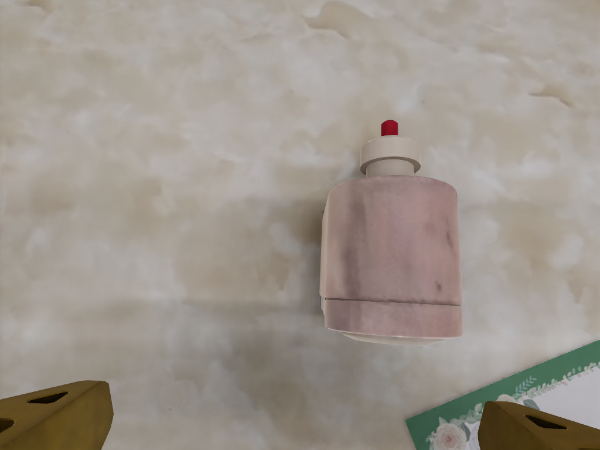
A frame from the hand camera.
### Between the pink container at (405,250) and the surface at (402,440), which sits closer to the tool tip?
pink container at (405,250)

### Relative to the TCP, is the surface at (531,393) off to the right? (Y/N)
Y

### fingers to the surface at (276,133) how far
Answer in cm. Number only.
17.9

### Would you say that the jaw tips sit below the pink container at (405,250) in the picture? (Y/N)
Y

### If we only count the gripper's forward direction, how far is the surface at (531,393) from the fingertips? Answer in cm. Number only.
9.3

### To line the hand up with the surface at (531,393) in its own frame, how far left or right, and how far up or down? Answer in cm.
right: 13.0, then down: 8.1

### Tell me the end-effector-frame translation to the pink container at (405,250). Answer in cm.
right: 3.8, then up: 2.4, then forward: 4.8

